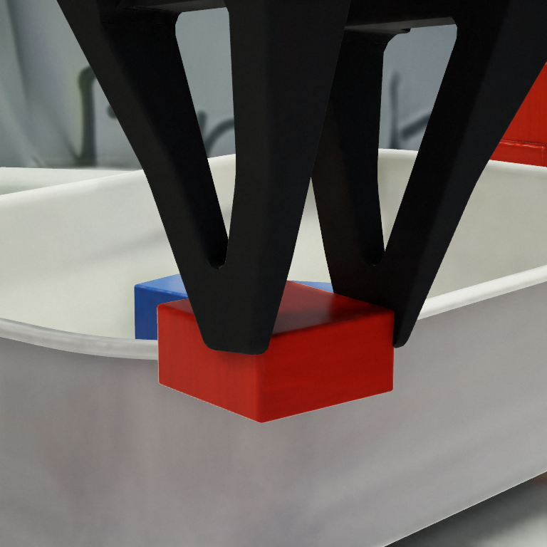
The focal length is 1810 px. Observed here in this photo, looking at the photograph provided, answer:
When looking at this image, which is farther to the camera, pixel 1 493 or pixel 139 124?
pixel 1 493

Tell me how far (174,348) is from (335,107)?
56 mm

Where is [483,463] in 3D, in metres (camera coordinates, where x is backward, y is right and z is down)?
(-0.464, 0.054, 0.049)

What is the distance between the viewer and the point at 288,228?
0.30 meters

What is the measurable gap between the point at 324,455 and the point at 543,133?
0.30m

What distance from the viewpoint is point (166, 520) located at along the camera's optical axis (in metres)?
0.40

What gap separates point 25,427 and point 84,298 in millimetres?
165

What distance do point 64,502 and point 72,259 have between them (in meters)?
0.17

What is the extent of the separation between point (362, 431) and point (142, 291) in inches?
6.59

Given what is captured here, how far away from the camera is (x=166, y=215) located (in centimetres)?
31.7

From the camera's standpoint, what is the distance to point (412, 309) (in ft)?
1.06

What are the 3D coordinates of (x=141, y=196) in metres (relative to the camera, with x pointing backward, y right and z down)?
(-0.589, -0.043, -0.025)

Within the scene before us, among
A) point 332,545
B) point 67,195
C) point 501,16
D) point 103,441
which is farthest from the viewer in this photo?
point 67,195

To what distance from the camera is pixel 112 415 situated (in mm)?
391

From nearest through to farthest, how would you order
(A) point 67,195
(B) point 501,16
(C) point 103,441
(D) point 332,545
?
1. (B) point 501,16
2. (C) point 103,441
3. (D) point 332,545
4. (A) point 67,195

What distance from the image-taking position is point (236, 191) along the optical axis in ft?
0.98

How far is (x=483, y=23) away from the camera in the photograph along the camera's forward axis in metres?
0.31

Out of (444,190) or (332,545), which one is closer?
(444,190)

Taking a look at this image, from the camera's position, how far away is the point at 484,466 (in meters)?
0.47

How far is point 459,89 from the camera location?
0.32 meters

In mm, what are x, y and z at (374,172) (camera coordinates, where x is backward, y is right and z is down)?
(-342, 19, -19)

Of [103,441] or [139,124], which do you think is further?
[103,441]

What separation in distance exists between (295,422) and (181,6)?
118 mm
